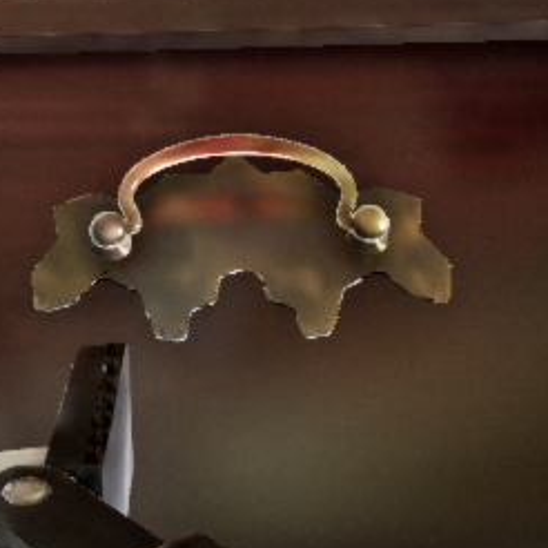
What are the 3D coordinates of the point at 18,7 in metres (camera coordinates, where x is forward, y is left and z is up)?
(0.289, 0.073, 0.076)

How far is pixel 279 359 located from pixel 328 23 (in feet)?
0.339

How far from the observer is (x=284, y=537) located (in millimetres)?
217

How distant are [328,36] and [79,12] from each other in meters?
0.071

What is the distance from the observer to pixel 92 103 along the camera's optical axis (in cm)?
27.8

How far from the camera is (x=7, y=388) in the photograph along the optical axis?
0.232 metres

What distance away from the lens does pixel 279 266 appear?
0.824 ft

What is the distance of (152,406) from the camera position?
231 millimetres

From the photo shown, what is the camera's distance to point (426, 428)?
0.232 metres

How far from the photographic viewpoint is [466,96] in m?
0.285

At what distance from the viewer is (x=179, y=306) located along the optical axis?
244 millimetres

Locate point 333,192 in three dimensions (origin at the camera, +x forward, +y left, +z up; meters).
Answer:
(0.264, -0.015, 0.021)

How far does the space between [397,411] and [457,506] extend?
23 mm

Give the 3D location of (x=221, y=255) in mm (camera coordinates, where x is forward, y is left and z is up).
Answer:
(252, 13, 5)

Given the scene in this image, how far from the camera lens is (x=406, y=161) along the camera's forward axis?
0.272m

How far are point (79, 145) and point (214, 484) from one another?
0.322ft

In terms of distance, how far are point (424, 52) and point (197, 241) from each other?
9.1cm
